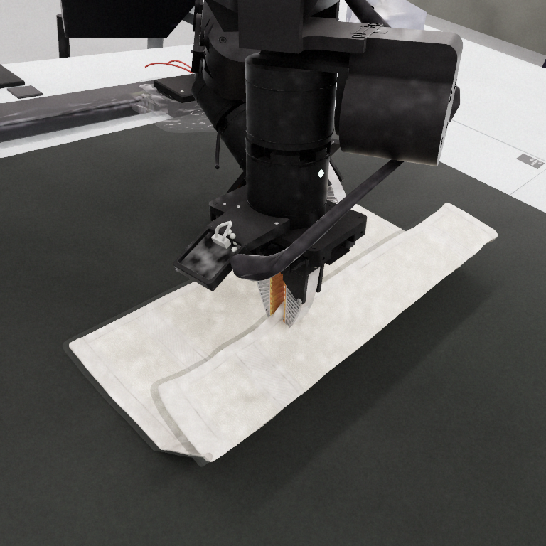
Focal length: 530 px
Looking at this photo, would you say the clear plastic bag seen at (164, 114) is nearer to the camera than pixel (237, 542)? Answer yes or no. no
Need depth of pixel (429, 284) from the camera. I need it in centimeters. ~51.9 centimeters
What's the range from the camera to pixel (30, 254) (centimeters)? ~53.8 centimeters
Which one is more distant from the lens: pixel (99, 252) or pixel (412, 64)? pixel (99, 252)
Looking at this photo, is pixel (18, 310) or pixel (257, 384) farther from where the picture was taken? pixel (18, 310)
